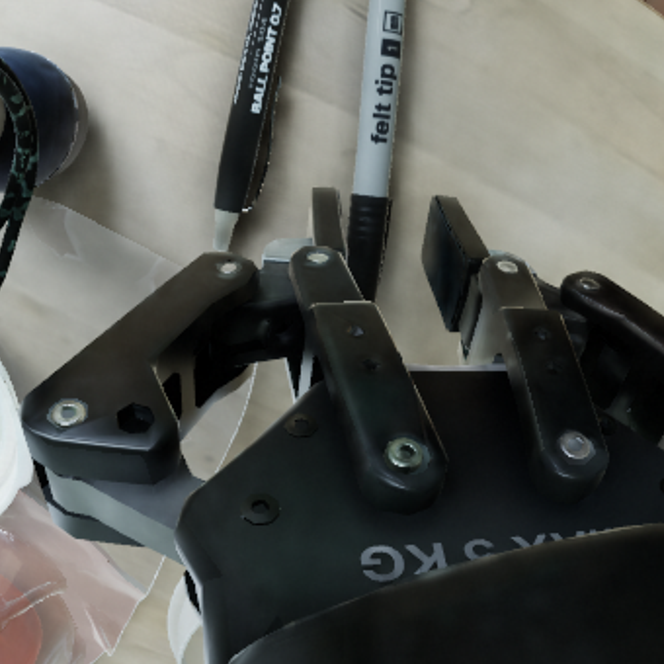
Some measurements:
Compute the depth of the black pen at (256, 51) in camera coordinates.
Roughly 16.3 cm.
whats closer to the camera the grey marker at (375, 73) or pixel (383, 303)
The grey marker at (375, 73).
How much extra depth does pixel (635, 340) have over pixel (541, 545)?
Roughly 6.7 cm.
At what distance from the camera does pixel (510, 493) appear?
Roughly 8.2 cm.
